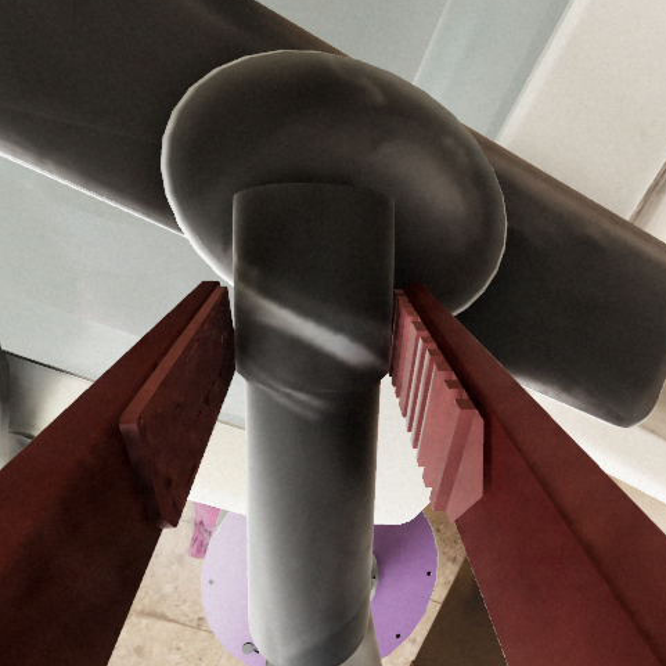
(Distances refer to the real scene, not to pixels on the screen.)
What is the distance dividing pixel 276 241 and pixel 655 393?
0.463 feet

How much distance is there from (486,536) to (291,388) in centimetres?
3.9

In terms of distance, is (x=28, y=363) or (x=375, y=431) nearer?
(x=375, y=431)

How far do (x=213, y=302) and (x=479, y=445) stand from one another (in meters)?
0.052

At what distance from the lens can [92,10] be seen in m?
0.079

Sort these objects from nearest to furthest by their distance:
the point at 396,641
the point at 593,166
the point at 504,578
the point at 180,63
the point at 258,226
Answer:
the point at 504,578, the point at 258,226, the point at 180,63, the point at 593,166, the point at 396,641

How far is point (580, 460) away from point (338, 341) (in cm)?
4.1

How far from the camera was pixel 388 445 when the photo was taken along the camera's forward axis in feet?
0.490

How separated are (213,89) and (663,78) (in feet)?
0.507

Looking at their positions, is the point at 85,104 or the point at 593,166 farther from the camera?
the point at 593,166

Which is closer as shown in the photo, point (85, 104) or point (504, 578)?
point (504, 578)

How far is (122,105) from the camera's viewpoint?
8.1 centimetres

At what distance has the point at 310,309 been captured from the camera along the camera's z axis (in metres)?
0.062

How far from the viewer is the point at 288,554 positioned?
7.3cm

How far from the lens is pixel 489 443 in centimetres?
3.9

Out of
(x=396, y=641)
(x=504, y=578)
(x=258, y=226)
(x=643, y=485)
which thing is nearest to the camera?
(x=504, y=578)

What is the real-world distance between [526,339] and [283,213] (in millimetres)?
88

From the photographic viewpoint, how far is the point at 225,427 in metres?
0.139

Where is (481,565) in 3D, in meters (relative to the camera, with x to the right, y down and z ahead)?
(0.018, 0.029, 0.041)

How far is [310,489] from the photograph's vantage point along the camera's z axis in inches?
2.75

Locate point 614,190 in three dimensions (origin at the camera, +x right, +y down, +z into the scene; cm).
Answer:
(10.7, -5.4, 12.6)

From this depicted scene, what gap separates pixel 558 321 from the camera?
0.351ft

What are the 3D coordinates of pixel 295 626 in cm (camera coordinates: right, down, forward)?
(-0.9, 6.7, 7.5)
